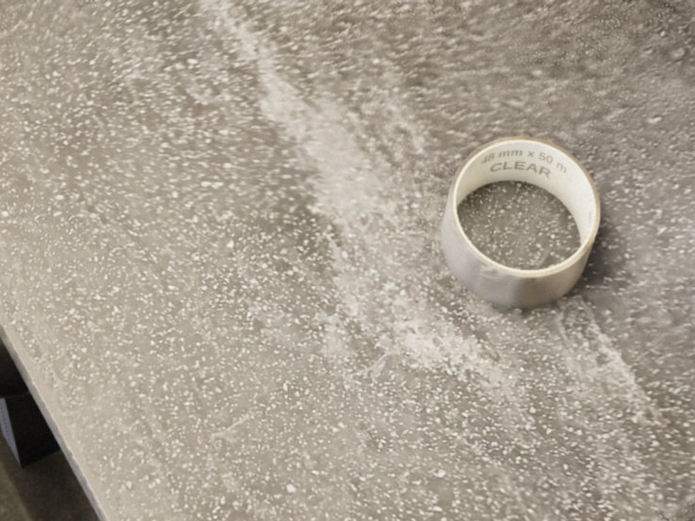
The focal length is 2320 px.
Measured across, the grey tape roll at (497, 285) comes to 0.08 m.
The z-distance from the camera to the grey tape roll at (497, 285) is 1.28 m.
